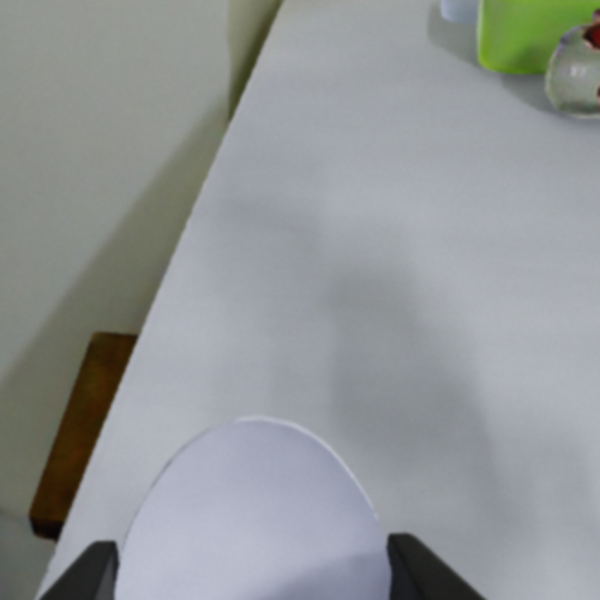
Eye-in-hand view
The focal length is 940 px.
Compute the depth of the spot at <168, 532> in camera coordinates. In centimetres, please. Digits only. 10.9
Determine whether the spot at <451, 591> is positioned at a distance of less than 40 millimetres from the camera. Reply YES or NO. NO
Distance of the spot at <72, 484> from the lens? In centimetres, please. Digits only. 78.9
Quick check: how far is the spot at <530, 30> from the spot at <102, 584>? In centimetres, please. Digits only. 77.7
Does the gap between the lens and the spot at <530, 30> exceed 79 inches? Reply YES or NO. NO
